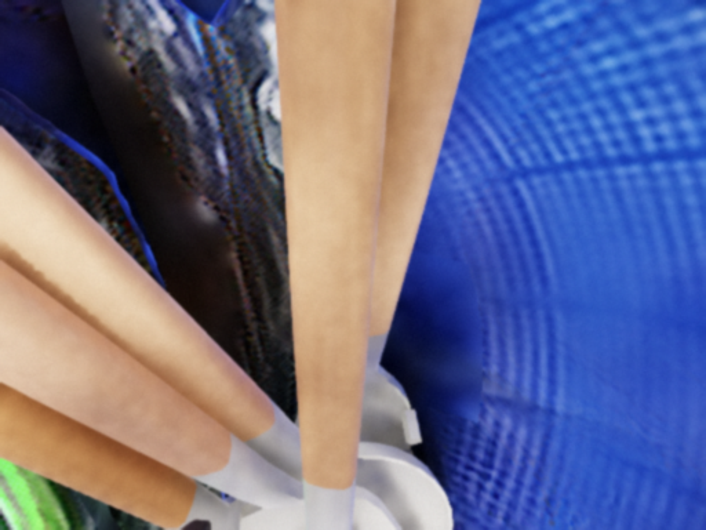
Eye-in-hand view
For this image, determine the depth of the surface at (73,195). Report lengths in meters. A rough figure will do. 0.17 meters or so.
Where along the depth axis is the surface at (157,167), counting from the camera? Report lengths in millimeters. Roughly 175 millimeters from the viewpoint.
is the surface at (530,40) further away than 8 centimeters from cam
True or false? true
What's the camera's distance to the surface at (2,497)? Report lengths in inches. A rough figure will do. It's 7 inches away.
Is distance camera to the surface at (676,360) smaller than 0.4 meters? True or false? true
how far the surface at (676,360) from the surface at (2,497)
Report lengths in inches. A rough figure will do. I'd say 8 inches.
